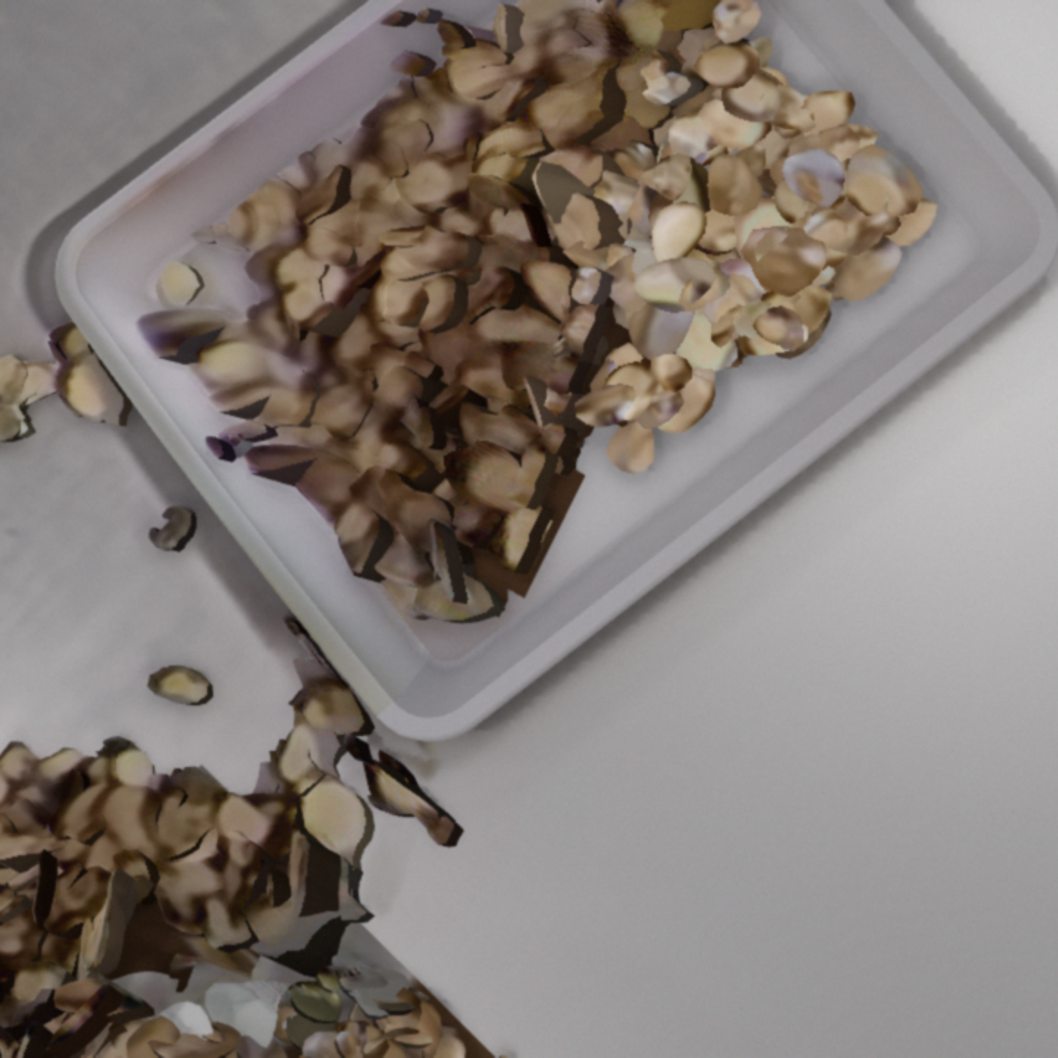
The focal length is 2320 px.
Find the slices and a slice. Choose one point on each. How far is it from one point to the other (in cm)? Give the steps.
Slices: at (454, 390), depth ≈ 75.1 cm
Slice: at (15, 854), depth ≈ 72.6 cm
Gap in the image plane ≈ 20.0 cm
Depth gap = 75.1 - 72.6 = 2.5 cm
Total distance = √(gap in the image plane² + depth gap²) = √(20.0² + 2.5²) = 20.2 cm
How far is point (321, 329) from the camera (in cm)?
75.6
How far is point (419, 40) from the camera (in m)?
0.772
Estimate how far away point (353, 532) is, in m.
0.745
